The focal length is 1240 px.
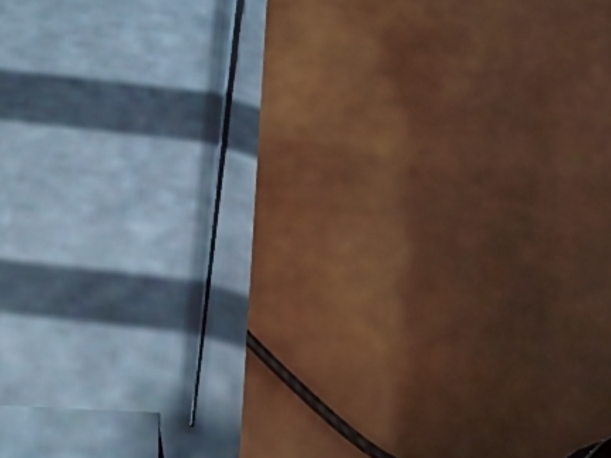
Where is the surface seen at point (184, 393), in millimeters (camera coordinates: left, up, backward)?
(12, -17, -126)

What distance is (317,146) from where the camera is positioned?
109.7 centimetres

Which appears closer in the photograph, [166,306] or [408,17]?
[166,306]

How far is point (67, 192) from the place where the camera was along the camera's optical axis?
0.449 feet

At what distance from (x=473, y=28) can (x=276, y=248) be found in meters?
0.318

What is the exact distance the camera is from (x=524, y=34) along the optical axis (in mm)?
1205

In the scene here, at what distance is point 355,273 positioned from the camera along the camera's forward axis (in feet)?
3.389

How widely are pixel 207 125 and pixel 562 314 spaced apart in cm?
92.9

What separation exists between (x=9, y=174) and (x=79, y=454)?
0.114 feet

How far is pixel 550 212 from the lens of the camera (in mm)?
1098

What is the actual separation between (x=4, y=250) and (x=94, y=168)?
0.015 metres

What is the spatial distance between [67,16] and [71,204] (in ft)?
0.091

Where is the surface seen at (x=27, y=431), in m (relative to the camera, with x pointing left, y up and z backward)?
(0.028, -0.020, -0.121)

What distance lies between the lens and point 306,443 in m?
0.944

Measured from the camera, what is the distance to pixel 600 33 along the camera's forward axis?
1221mm

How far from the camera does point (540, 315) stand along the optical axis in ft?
3.411

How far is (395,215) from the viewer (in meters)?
1.071

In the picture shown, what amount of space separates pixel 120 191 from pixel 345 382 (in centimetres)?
85.0

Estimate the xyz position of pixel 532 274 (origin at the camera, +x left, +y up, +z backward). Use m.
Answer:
(-0.186, -0.039, -1.060)
